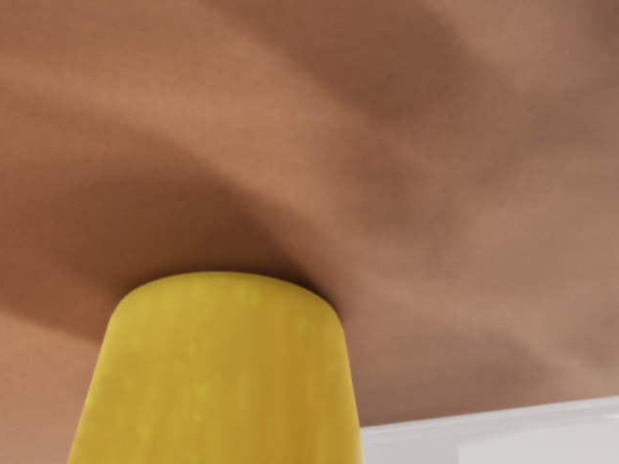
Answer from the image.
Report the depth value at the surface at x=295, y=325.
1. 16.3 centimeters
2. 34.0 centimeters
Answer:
1.
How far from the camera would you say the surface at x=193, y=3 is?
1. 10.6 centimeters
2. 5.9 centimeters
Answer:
1.
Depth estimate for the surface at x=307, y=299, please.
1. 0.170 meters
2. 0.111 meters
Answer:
1.
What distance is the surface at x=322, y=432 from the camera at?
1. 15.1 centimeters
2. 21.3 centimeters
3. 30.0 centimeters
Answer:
1.
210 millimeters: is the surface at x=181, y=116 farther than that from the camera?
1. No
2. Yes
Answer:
1.
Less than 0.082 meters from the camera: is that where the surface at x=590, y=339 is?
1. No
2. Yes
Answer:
1.
